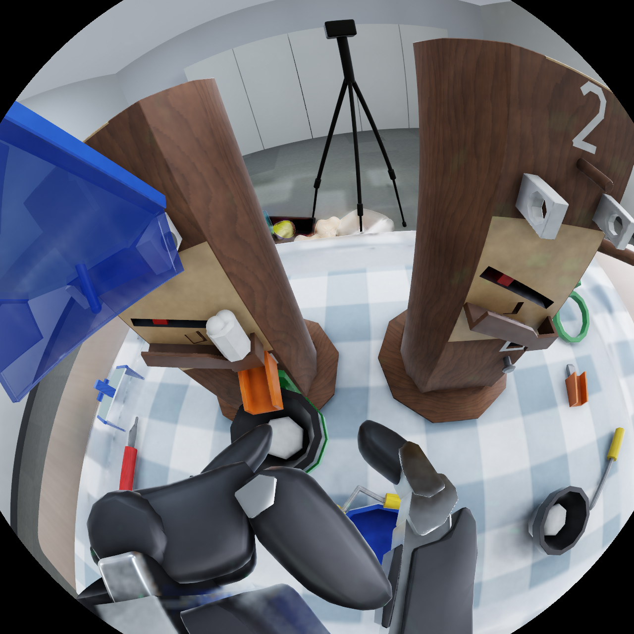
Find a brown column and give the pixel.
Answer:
[482, 208]

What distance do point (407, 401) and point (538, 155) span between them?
0.221 meters

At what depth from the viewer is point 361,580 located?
25mm

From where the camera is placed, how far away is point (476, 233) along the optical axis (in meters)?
0.083

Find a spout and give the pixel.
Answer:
[258,385]

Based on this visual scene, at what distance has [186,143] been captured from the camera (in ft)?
0.224

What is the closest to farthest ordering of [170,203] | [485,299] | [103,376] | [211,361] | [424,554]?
[424,554]
[170,203]
[485,299]
[211,361]
[103,376]

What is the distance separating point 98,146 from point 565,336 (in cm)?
42.2

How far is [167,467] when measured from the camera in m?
0.225

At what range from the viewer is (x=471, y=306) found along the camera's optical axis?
11.0cm

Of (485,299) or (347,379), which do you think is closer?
(485,299)

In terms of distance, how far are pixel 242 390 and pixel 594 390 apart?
386 millimetres

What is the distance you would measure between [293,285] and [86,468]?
0.437 m

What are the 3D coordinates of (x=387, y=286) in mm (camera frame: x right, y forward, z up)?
(92, 322, 40)

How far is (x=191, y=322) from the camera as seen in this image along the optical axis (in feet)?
0.442

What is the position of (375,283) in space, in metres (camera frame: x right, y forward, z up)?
(0.077, 0.329, 0.045)

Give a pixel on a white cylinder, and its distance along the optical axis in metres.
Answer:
(232,334), 0.121 metres

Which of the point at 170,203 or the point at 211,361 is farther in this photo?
the point at 211,361

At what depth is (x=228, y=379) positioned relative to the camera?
18.5 cm

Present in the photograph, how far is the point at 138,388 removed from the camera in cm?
29.8
